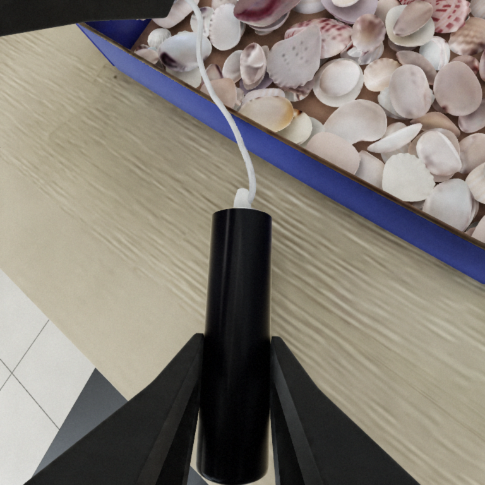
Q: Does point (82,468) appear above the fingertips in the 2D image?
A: No
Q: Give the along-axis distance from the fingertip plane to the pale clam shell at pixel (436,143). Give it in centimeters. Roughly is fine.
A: 7 centimeters
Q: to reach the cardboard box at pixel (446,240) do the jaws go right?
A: Yes
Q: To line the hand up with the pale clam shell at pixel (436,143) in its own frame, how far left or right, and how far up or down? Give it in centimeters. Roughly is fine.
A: Right: 9 centimeters, up: 6 centimeters
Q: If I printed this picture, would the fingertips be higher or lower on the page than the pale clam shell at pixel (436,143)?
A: Lower
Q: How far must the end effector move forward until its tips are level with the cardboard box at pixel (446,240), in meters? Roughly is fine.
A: 0.03 meters
